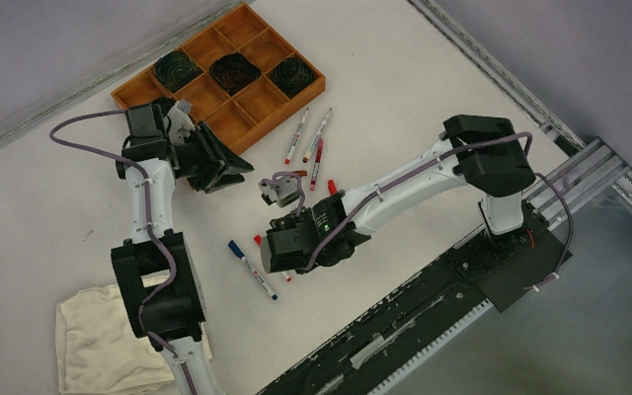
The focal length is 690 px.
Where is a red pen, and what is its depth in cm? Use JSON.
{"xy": [319, 148], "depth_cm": 137.7}
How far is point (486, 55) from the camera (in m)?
1.528
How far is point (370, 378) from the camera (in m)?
1.191
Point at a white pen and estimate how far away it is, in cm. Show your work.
Position in the image: (259, 279)
Edge pixels: (242, 257), (276, 299)
Apparent size = sqrt((276 - 242)^2 + (299 - 257)^2) = 54 px
Real size ≈ 10.1 cm
Distance from the camera = focal length * real size / apparent size = 690 * 10.1 / 54 = 129.1 cm
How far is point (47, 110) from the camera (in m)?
1.451
